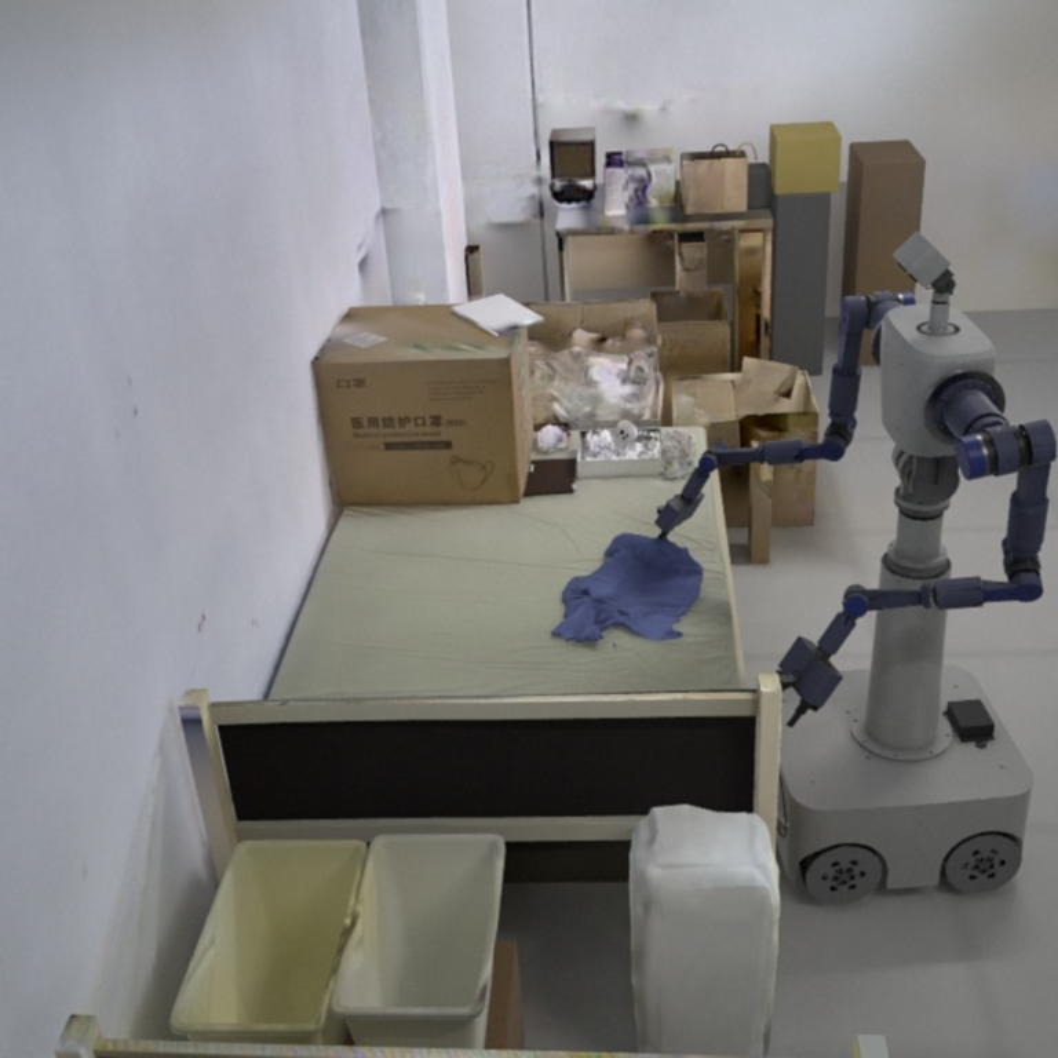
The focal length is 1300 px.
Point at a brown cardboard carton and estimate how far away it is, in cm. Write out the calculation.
Pixel: (415, 396)
Edge pixels: (319, 408), (531, 402)
Size in the image = √((531 − 319)² + (408 − 402)²) = 212 px
Real size ≈ 70.9 cm
Depth = focal length × real size ÷ size in the image = 1300 × 70.9 ÷ 212 = 434.8 cm
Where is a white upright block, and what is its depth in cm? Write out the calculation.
Pixel: (722, 900)
Edge pixels: (630, 930), (778, 930)
Size in the image = 778 − 630 = 148 px
Real size ≈ 29.2 cm
Depth = focal length × real size ÷ size in the image = 1300 × 29.2 ÷ 148 = 256.5 cm
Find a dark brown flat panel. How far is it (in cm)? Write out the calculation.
Pixel: (536, 485)
Edge pixels: (527, 477), (575, 476)
Size in the image = √((575 − 527)² + (477 − 476)²) = 48 px
Real size ≈ 15.9 cm
Depth = focal length × real size ÷ size in the image = 1300 × 15.9 ÷ 48 = 430.6 cm
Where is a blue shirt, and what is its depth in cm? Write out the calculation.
Pixel: (626, 590)
Edge pixels: (567, 584), (698, 597)
Size in the image = √((698 − 567)² + (597 − 584)²) = 132 px
Real size ≈ 36.9 cm
Depth = focal length × real size ÷ size in the image = 1300 × 36.9 ÷ 132 = 363.4 cm
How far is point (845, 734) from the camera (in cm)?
330.5
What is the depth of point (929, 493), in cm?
289.0
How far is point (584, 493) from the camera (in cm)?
418.0
